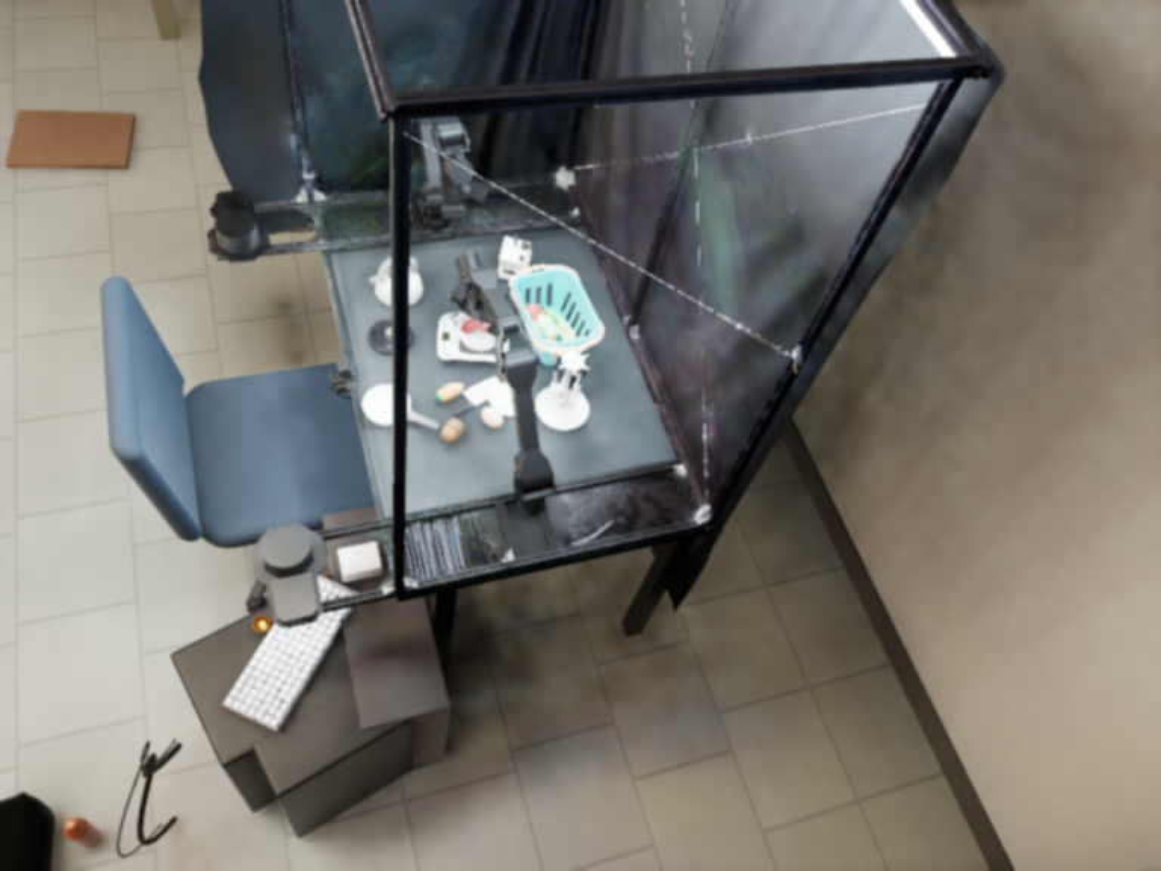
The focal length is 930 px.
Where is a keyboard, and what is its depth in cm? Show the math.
Position in the image: (280, 658)
Endpoints: (263, 641), (314, 671)
Apparent size = sqrt((314 - 263)^2 + (671 - 641)^2) = 59 px
True size ≈ 14.0 cm
Distance = focal length * true size / apparent size = 930 * 14.0 / 59 = 220.7 cm
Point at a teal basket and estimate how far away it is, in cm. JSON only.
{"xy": [564, 274], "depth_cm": 245.6}
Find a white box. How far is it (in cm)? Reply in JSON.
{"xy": [356, 558], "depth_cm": 228.0}
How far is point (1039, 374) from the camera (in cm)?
219.1
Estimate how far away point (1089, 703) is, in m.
2.218
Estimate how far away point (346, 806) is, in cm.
244.9
